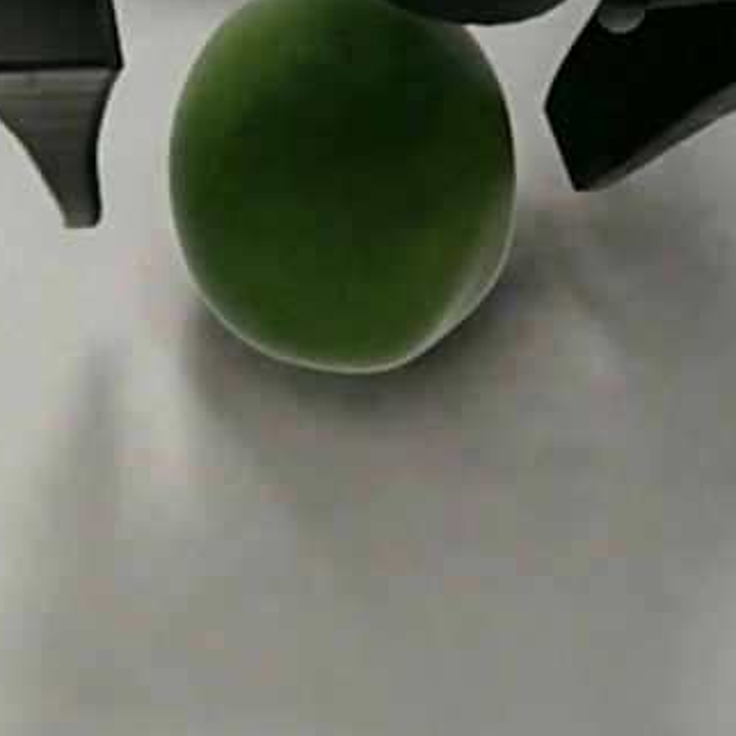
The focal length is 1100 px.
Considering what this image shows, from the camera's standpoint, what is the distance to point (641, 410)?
22.5 centimetres

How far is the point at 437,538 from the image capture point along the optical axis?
21.3 cm

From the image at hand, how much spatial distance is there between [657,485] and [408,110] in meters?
0.089

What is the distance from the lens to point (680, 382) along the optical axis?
0.228 meters

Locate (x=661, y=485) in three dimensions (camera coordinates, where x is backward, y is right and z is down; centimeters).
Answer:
(-21.8, 5.6, 2.2)

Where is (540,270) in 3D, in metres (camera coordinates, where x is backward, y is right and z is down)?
(-0.239, 0.036, -0.021)

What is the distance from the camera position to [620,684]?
0.201 metres

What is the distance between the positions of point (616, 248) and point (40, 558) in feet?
0.446

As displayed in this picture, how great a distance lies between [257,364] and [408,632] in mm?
63

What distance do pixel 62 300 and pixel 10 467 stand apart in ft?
0.129

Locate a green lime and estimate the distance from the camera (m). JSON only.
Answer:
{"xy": [398, 206], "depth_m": 0.178}

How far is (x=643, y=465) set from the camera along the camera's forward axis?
0.220 metres

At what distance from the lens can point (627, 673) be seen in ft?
0.663

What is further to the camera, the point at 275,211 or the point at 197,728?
the point at 197,728

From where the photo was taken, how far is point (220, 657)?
20.2 centimetres

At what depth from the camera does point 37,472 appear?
0.713 feet
